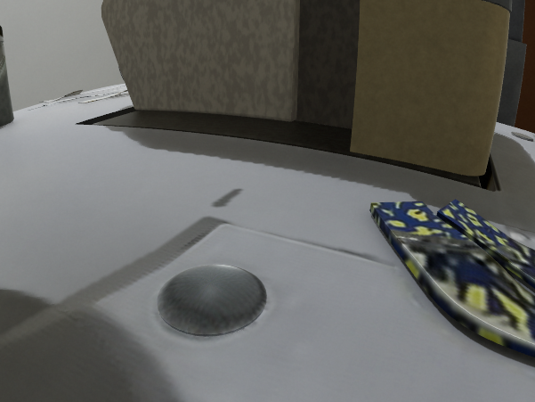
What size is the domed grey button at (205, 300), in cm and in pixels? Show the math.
True span ≈ 2.4 cm
Endpoints: (156, 304), (266, 296)
Span in the image = √((266 − 156)² + (304 − 296)²) = 110 px
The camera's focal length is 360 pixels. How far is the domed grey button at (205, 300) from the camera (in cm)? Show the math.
Distance = focal length × true span ÷ span in the image = 360 × 2.4 ÷ 110 = 7.9 cm
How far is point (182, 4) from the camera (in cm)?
22.6
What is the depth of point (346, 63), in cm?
20.5
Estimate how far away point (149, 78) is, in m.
0.275
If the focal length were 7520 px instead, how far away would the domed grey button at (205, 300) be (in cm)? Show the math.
Distance = focal length × true span ÷ span in the image = 7520 × 2.4 ÷ 110 = 164.1 cm
